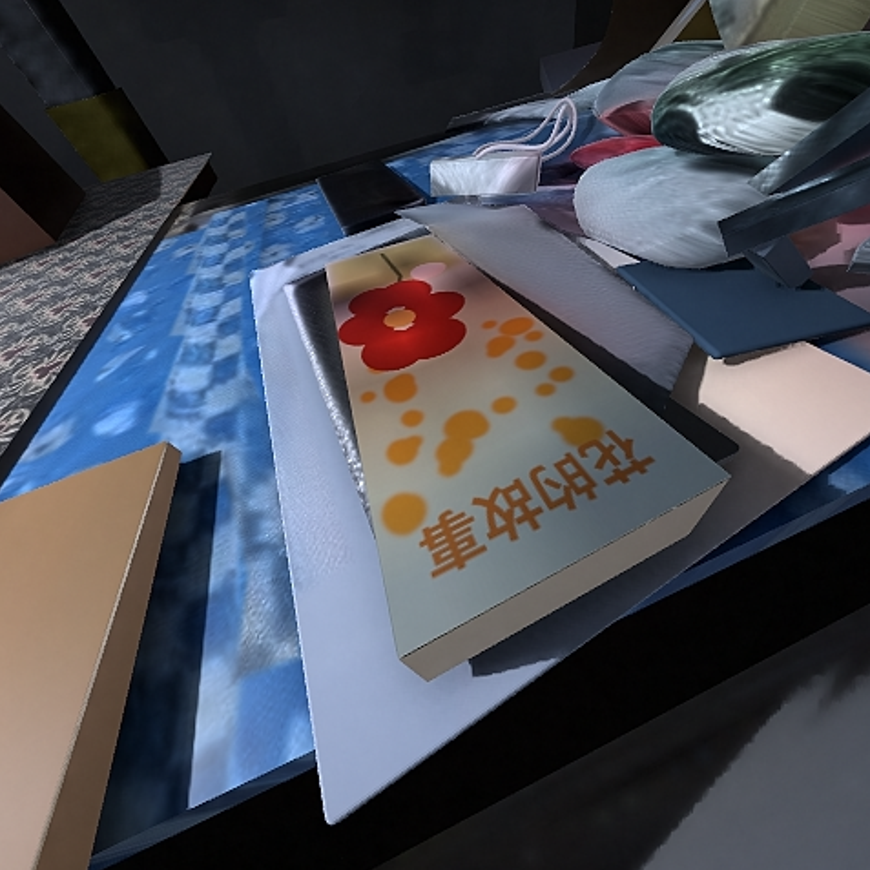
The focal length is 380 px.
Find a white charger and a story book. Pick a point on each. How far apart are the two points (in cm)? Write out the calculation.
White charger: pixel (524, 168), depth ≈ 25.9 cm
Story book: pixel (577, 487), depth ≈ 8.4 cm
Offset across the image ≈ 17.0 cm
Depth offset = 25.9 − 8.4 = 17.5 cm
Straight-line distance = √(offset across the image² + depth offset²) = √(17.0² + 17.5²) = 24.4 cm
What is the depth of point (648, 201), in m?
0.177
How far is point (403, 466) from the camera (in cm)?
9.9
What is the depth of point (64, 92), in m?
0.902
